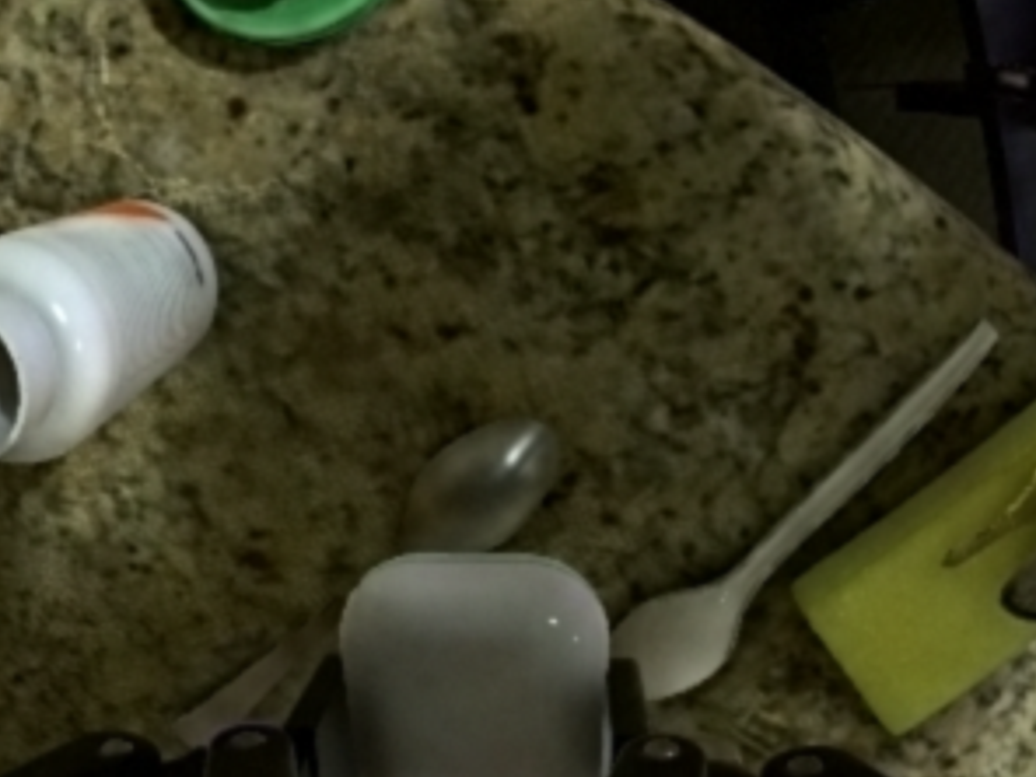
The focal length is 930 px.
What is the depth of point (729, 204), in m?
0.254
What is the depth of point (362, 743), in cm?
15.0
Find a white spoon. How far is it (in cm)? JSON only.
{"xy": [691, 624], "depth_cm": 28.4}
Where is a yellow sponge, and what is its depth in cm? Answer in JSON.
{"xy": [936, 610], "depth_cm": 27.8}
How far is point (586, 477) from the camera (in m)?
0.280
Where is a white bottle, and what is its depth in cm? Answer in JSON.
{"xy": [29, 369], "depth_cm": 16.0}
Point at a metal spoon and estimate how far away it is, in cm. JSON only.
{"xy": [467, 498], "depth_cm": 26.7}
